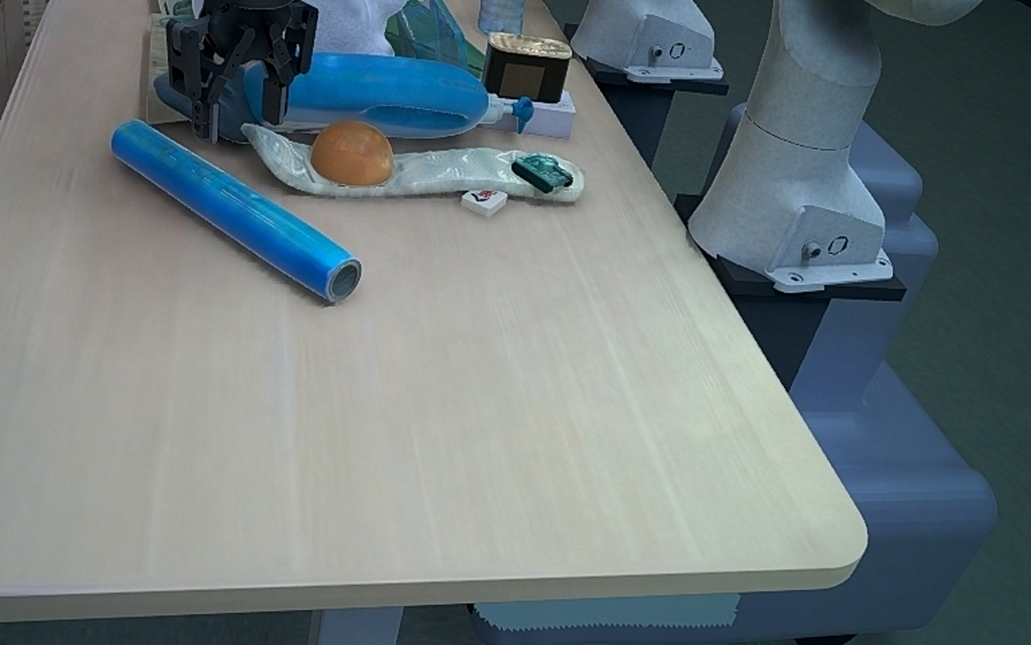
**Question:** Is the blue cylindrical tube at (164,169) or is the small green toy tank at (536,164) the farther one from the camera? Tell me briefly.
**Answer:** The small green toy tank, it's more distant.

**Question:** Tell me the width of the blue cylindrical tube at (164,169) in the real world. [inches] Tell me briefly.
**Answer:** My estimate is 1.8 inches.

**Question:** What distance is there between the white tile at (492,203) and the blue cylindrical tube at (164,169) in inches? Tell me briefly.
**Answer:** Approximately 12.5 inches.

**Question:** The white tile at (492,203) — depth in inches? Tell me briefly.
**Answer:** Its depth is about 41.9 inches.

